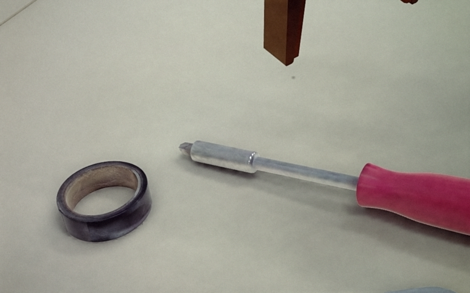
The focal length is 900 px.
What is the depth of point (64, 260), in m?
0.389
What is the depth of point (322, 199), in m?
0.399
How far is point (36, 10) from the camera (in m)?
0.593
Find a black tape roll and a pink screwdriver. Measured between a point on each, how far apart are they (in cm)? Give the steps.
Black tape roll: at (134, 218), depth ≈ 39.6 cm
Pink screwdriver: at (440, 201), depth ≈ 35.9 cm
Difference across the image ≈ 12.7 cm
Depth difference = 39.6 − 35.9 = 3.7 cm
Straight-line distance = √(difference across the image² + depth difference²) = √(12.7² + 3.7²) = 13.2 cm
